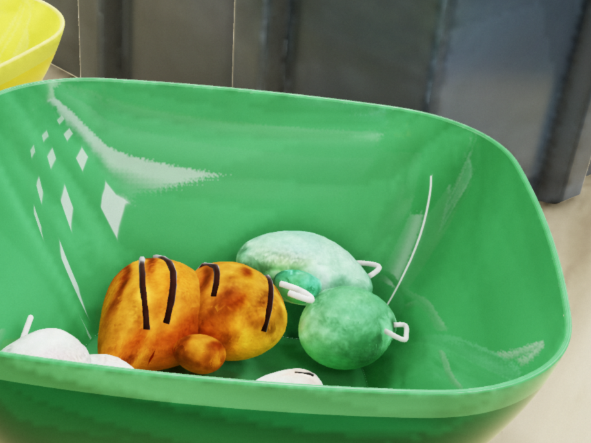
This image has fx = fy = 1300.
distance camera to the plush tiger at <150, 303> (cm): 43
distance from camera to the spot at pixel <580, 386> (cm): 49
depth separation the spot at pixel <2, 26> to the spot at pixel <118, 53> (cm): 10
the spot at pixel <557, 358>/the spot at pixel <166, 108> farther from lens: spot at pixel <166, 108>
